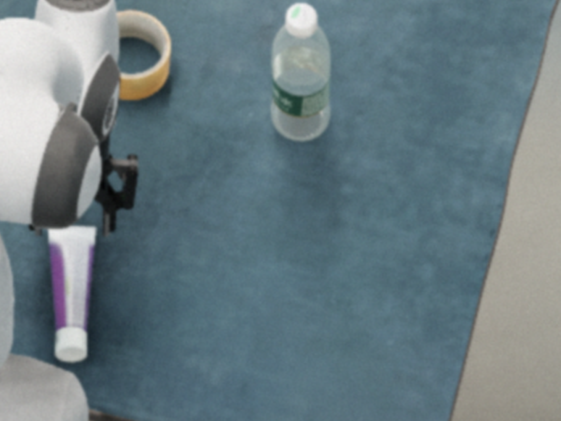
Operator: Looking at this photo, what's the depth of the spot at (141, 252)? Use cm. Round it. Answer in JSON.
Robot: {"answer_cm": 404}
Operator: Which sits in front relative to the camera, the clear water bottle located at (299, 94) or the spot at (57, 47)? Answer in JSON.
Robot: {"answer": "spot at (57, 47)"}
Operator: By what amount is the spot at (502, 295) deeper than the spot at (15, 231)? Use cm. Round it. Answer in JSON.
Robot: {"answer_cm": 84}
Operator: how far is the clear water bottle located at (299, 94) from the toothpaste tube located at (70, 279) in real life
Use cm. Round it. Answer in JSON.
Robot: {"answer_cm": 32}
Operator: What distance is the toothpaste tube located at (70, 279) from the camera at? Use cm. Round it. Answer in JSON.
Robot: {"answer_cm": 399}
